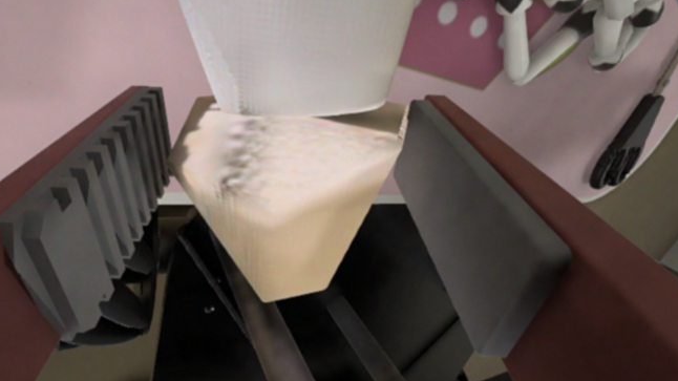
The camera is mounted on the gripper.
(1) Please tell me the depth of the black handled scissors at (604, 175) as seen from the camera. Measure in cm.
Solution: That's 32.8 cm.
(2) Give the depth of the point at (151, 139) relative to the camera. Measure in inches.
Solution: 2.2 in, roughly.
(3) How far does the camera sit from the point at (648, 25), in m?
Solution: It's 0.241 m away.
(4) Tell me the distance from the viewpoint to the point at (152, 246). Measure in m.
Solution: Around 0.221 m.
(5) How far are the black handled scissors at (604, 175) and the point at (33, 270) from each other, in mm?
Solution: Straight line: 381 mm.
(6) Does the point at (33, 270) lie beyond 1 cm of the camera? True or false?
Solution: true
